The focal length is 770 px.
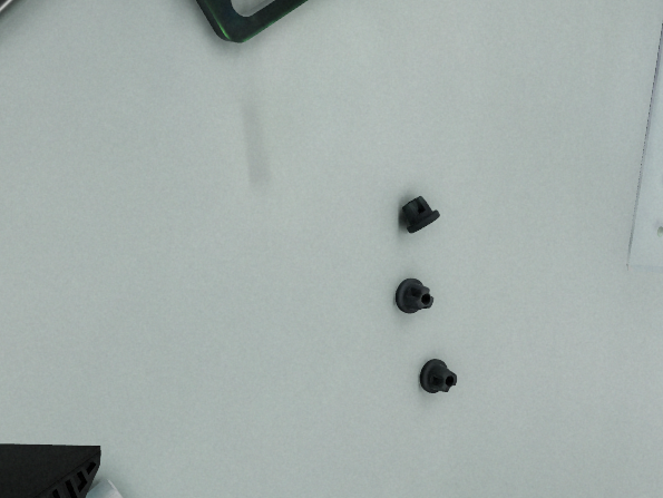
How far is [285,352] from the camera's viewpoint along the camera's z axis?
384mm

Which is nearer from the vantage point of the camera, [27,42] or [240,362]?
[27,42]

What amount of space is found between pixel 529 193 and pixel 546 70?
0.254ft

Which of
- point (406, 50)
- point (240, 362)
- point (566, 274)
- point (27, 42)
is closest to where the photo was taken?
point (27, 42)

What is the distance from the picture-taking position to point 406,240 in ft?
1.379

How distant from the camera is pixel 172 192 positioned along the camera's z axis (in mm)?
343

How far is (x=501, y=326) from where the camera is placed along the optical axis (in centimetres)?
47.1

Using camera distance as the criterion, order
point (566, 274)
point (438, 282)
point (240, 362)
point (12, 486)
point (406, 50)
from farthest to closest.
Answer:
point (566, 274) > point (438, 282) > point (406, 50) > point (240, 362) > point (12, 486)

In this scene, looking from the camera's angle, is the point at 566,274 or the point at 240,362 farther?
the point at 566,274

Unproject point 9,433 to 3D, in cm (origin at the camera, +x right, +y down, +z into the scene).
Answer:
(-12.5, 7.2, 31.7)

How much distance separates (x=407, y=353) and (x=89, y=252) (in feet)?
0.601

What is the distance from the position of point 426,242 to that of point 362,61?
0.105m

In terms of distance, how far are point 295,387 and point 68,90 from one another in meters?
0.174

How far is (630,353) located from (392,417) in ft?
0.733

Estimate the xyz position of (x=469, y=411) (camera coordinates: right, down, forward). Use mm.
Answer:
(83, 98, 462)

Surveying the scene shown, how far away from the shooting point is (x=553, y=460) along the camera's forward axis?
1.682 feet

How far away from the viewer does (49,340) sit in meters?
0.321

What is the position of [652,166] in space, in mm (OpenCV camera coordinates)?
(233, -60, 541)

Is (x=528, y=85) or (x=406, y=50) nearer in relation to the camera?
(x=406, y=50)

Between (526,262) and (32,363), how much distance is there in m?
0.290

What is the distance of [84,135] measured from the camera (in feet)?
1.049

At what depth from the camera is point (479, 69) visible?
43.8 centimetres

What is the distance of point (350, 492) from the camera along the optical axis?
0.416 metres
